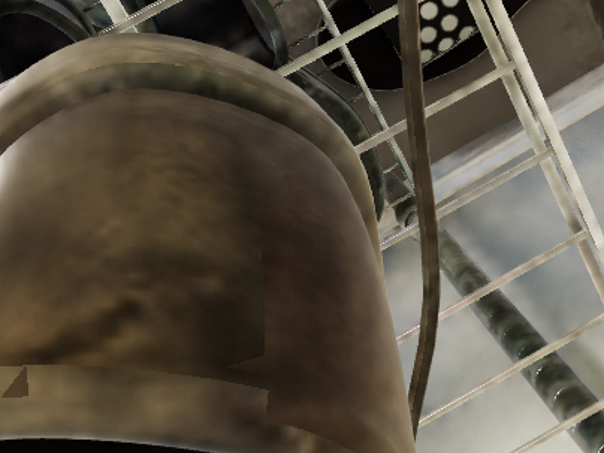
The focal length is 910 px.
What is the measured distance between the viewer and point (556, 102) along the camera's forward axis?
845 mm

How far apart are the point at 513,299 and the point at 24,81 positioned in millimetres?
503

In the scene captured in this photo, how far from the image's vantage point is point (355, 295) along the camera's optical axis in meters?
0.114

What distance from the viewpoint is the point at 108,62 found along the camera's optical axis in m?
0.146

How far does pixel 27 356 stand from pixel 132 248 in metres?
0.017

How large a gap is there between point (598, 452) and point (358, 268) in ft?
1.027

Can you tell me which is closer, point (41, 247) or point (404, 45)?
point (41, 247)

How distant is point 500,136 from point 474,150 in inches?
1.07

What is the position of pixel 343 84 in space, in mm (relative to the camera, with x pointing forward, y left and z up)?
(841, -38, 132)

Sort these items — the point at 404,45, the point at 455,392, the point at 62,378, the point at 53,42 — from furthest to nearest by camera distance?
the point at 53,42 → the point at 455,392 → the point at 404,45 → the point at 62,378

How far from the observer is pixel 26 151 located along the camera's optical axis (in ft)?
0.431

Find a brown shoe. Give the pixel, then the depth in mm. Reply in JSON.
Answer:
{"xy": [93, 396], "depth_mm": 86}

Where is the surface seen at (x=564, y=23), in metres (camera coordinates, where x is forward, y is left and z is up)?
(0.850, -0.251, 0.195)

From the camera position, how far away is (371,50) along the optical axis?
0.815m

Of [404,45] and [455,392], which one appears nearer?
[404,45]

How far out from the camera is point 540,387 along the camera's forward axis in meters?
0.456

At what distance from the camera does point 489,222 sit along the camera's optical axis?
2.406 feet

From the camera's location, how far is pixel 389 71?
823 mm
